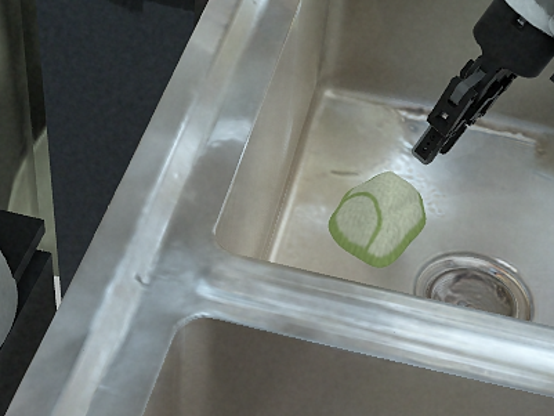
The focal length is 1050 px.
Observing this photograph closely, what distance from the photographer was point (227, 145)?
0.725 meters

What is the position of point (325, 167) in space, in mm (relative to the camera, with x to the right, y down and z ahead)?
(49, -41, 1065)

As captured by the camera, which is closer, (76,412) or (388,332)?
(76,412)

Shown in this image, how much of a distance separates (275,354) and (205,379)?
58mm

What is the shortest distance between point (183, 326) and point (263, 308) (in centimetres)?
4.9

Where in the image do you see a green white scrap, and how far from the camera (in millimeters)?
(384,202), 1016 millimeters

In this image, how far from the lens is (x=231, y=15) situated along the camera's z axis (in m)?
0.821

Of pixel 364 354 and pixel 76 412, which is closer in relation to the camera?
pixel 76 412

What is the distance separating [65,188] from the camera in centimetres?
107.5

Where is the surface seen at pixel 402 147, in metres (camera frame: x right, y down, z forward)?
(0.133, -0.064, 1.105)

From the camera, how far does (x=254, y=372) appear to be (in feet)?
2.113

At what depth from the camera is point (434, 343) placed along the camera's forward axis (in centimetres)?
62.2

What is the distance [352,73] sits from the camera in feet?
3.737

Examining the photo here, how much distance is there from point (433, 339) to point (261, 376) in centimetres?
10.8

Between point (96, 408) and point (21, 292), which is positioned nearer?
point (96, 408)

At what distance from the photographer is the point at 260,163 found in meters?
0.821

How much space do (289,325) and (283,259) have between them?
1.149ft

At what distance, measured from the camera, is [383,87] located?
44.96 inches
